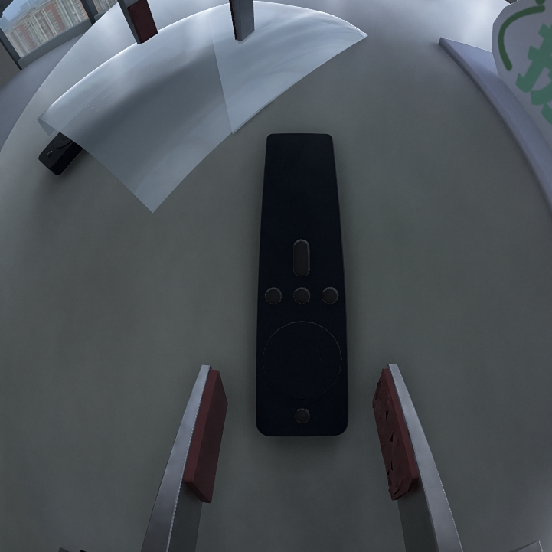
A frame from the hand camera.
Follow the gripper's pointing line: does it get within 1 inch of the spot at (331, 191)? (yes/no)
No
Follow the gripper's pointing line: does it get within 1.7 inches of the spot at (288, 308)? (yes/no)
Yes
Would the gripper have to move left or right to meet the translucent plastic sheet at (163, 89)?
Left
